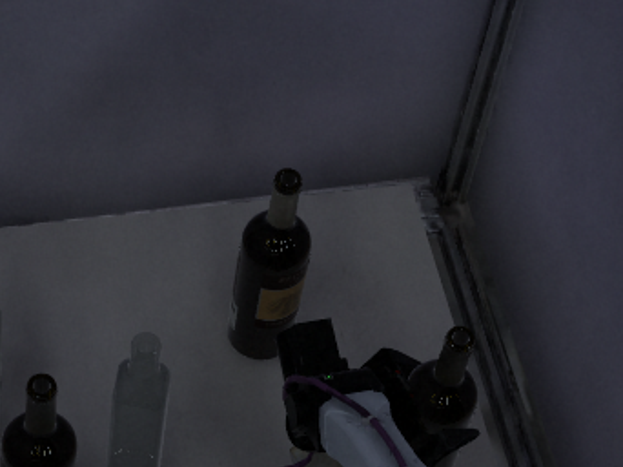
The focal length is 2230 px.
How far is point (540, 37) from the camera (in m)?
2.38
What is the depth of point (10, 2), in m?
2.26
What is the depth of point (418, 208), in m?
2.62
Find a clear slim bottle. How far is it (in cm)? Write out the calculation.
Position in the image: (139, 427)
Endpoints: (111, 410), (165, 417)
Span in the image = √((165 - 111)² + (417 - 410)²) = 54 px
Physical span ≈ 5.4 cm
Depth = focal length × physical span / span in the image = 2230 × 5.4 / 54 = 223.0 cm
